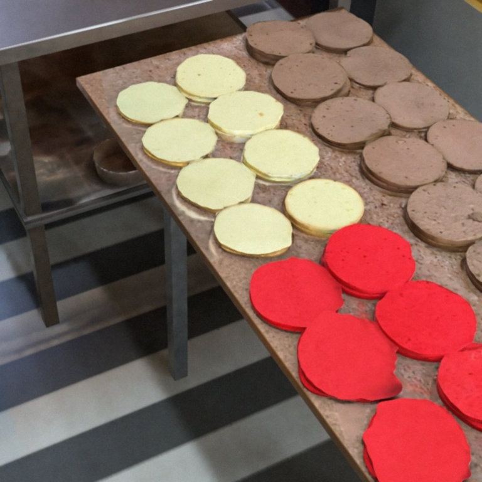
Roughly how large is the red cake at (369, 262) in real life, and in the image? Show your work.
Real span ≈ 15.6 cm
Edge pixels: (325, 247), (412, 277)
Span in the image = √((412 − 325)² + (277 − 247)²) = 92 px
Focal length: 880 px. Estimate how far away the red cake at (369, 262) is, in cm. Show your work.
Depth = focal length × real span / span in the image = 880 × 15.6 / 92 = 149.2 cm
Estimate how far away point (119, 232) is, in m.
2.745
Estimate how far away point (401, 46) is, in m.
3.021
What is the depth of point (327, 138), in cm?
175.2
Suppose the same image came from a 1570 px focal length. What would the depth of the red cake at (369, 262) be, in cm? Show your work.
Depth = focal length × real span / span in the image = 1570 × 15.6 / 92 = 266.2 cm
